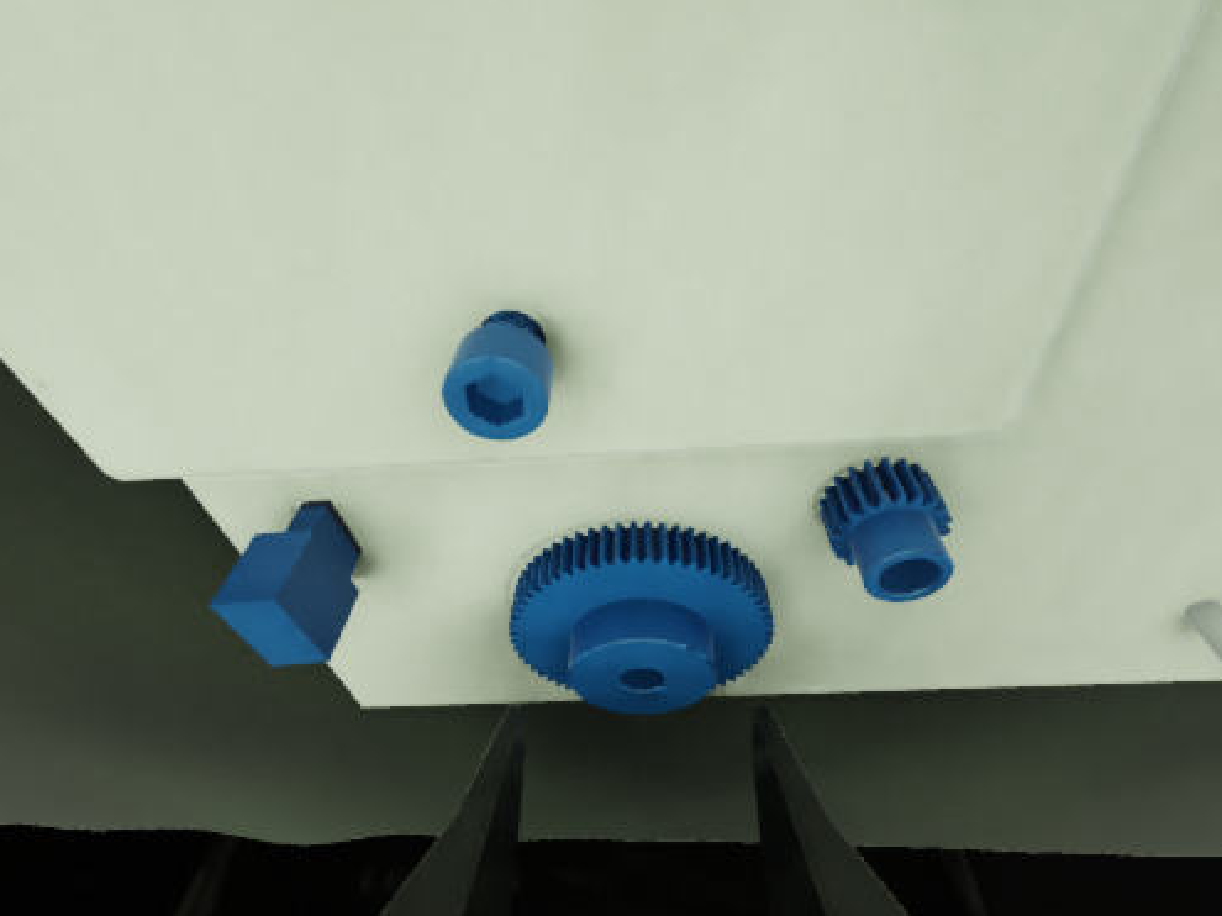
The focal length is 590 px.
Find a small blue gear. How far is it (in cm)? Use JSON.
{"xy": [889, 537], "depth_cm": 10.6}
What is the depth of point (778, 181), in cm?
6.9
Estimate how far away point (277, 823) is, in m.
0.259
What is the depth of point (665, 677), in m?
0.133
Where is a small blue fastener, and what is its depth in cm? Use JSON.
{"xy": [517, 396], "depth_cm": 7.7}
